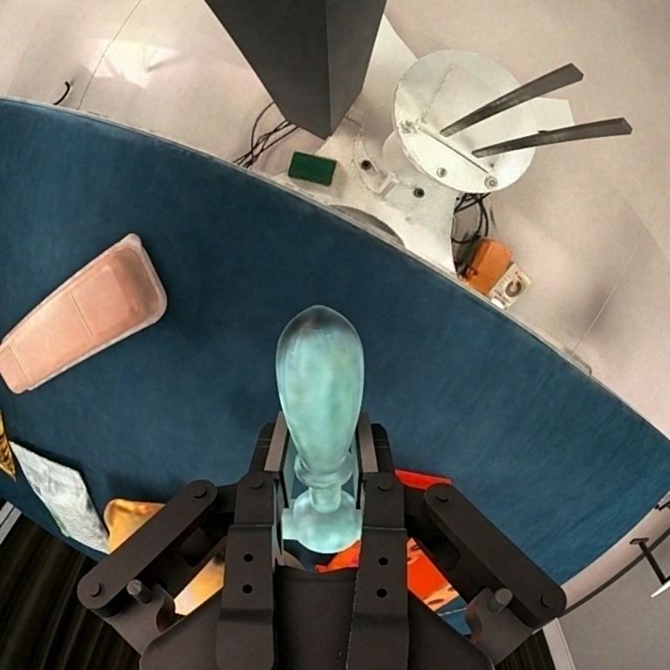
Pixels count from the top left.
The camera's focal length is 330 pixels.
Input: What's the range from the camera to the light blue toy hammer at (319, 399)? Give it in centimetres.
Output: Roughly 10.1 cm from the viewpoint.
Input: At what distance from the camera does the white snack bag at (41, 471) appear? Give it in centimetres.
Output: Roughly 22.8 cm from the viewpoint.
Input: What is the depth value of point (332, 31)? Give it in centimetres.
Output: Approximately 20.0 cm.
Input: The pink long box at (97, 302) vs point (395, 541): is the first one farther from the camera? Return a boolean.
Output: True
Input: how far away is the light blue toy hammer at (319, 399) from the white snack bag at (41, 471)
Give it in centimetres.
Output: Close to 35.9 cm.
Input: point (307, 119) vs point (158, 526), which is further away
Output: Point (307, 119) is further.
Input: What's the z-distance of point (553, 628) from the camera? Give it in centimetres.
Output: That's 56.6 cm.
